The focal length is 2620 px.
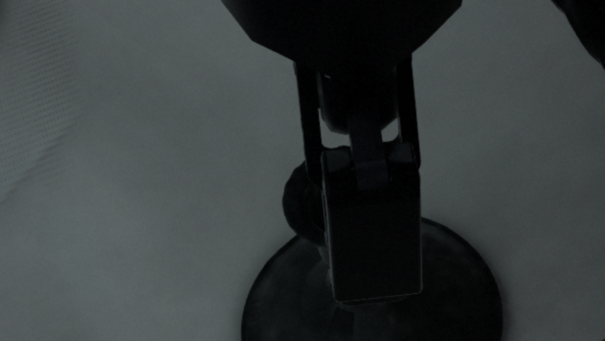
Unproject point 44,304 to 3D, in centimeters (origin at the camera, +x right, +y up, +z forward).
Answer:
(-9.5, -4.9, 96.9)

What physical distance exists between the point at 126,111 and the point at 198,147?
3.4cm

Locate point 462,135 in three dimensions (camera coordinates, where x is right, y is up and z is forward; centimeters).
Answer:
(6.0, 1.3, 98.5)

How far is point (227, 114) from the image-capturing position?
100.5 cm

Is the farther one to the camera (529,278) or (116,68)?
(116,68)

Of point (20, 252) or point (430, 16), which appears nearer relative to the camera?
point (430, 16)

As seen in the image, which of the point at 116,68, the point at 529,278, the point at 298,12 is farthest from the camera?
the point at 116,68

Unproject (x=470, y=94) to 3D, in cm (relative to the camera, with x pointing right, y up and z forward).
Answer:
(6.4, 2.9, 99.5)

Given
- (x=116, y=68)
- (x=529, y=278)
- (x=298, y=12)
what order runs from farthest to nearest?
1. (x=116, y=68)
2. (x=529, y=278)
3. (x=298, y=12)

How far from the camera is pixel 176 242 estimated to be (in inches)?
38.43

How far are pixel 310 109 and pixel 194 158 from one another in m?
0.213

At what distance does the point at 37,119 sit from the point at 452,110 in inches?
6.32

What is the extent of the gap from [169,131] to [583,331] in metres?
0.182

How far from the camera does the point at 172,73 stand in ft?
3.343

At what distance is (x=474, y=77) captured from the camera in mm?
999

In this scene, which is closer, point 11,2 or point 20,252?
point 20,252

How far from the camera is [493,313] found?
937 mm

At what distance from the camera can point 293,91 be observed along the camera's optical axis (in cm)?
100.7

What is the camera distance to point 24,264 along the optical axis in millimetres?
980

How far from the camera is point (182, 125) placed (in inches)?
39.56

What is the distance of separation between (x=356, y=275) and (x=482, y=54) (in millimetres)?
242

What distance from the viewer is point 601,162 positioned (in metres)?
0.971

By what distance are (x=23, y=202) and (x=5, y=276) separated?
33 millimetres
